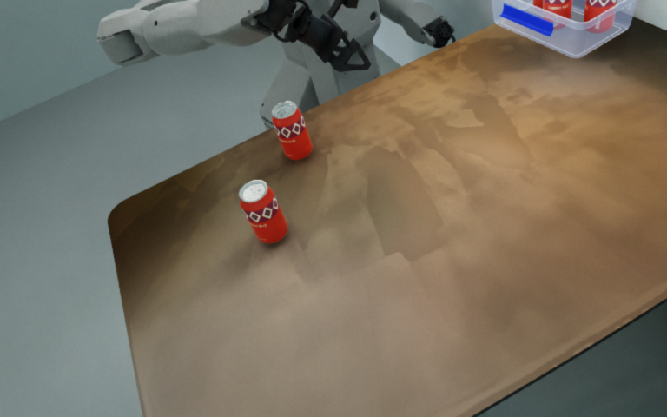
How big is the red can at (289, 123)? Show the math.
True span ~ 12.9 cm
Edge pixels: (281, 102), (302, 158)
Span in pixels = sqrt((302 - 281)**2 + (158 - 102)**2) = 60 px
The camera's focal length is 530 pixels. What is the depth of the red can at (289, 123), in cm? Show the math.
Depth = focal length * true span / span in pixels = 530 * 12.9 / 60 = 114.0 cm
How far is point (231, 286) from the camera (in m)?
0.973
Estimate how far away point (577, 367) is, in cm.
146.3
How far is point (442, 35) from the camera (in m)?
1.686
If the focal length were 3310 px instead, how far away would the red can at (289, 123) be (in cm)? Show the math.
Depth = focal length * true span / span in pixels = 3310 * 12.9 / 60 = 711.6 cm
